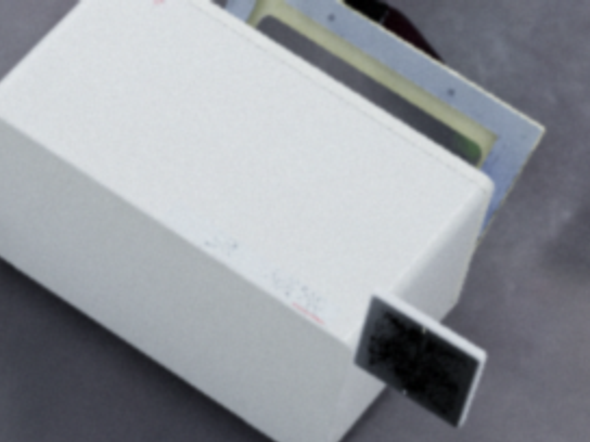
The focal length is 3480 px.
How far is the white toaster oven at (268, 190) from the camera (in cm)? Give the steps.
Real span: about 39.5 cm
Endpoints: (41, 39), (448, 310)
Span in the image = sqrt((448 - 41)^2 + (310 - 39)^2) = 489 px
Distance from the camera = focal length * real span / span in the image = 3480 * 39.5 / 489 = 281.1 cm
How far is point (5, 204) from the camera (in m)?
2.815
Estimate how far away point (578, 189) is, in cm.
299.6
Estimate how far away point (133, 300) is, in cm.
278.9
